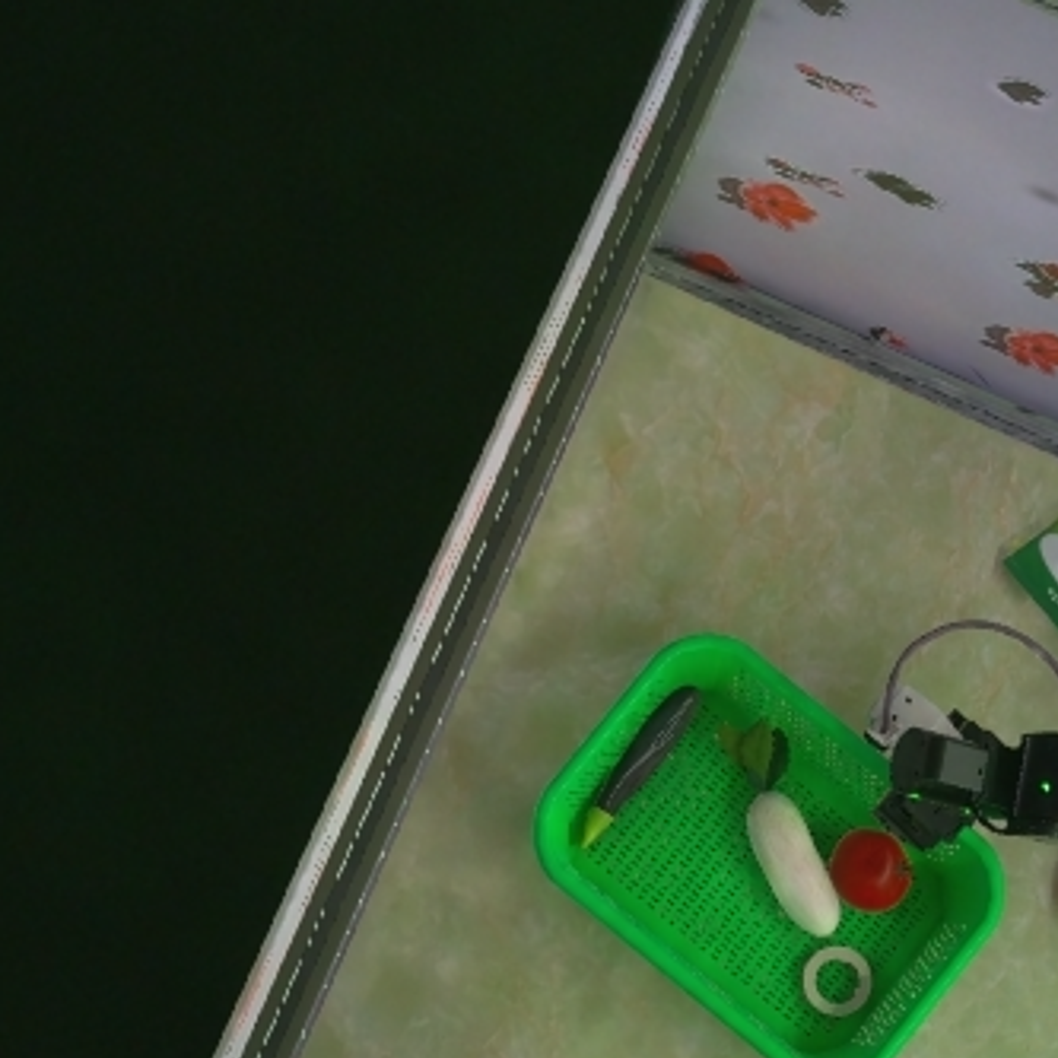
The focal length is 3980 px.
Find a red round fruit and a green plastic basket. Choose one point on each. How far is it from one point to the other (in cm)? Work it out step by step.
Red round fruit: at (881, 884), depth ≈ 344.6 cm
Green plastic basket: at (973, 865), depth ≈ 344.7 cm
Gap in the image plane ≈ 8.2 cm
Depth gap = 344.7 − 344.6 = 0.1 cm
Distance = √(gap in the image plane² + depth gap²) = √(8.2² + 0.1²) = 8.2 cm
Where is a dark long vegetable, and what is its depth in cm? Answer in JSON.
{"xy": [652, 745], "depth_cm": 348.3}
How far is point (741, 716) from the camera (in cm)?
352.6
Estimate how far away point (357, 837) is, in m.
2.490
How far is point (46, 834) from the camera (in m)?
4.236
